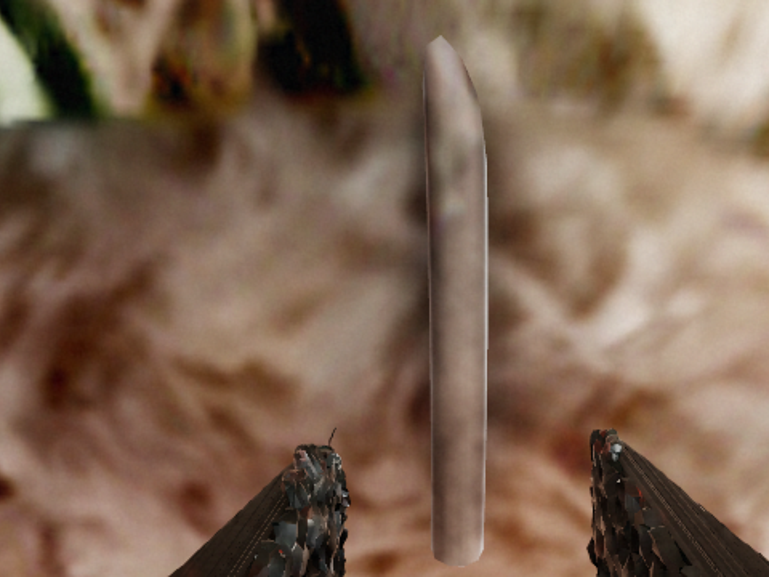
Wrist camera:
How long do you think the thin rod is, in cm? About 8.0 cm
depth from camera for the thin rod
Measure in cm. About 11.1 cm
